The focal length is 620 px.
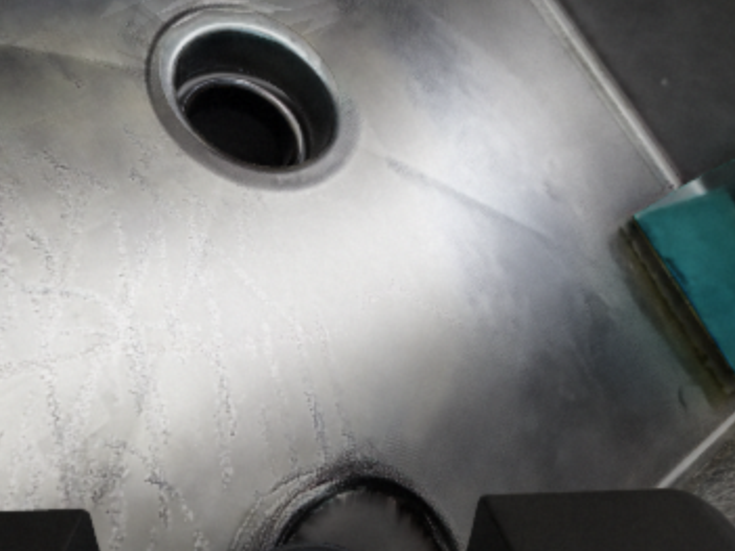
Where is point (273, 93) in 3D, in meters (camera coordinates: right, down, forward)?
(-0.056, -0.109, 0.366)

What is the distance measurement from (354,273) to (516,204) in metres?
0.122

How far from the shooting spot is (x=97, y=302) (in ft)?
0.768

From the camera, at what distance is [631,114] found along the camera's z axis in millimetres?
438

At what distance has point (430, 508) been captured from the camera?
262 mm

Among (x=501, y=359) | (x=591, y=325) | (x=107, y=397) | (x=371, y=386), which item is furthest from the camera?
(x=591, y=325)

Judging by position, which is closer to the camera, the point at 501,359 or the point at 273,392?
the point at 273,392

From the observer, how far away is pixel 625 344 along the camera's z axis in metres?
0.355

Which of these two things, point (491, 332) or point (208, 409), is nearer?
point (208, 409)

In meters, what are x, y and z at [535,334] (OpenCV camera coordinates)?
(0.086, 0.030, 0.330)

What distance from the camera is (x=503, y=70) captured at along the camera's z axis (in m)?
0.411

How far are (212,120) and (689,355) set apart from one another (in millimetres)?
310

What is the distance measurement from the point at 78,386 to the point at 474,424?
171 millimetres

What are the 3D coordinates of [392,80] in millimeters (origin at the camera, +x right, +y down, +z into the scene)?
(14, -114, 366)

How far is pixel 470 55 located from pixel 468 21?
0.029m

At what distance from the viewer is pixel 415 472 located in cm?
26.6

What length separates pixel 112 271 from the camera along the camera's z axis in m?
0.242

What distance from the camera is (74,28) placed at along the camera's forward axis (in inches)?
10.98

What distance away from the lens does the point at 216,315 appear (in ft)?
0.840

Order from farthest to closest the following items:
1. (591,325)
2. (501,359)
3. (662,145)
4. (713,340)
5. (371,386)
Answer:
(662,145) → (713,340) → (591,325) → (501,359) → (371,386)

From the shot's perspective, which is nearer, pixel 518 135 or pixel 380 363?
pixel 380 363

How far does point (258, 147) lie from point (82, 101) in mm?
126
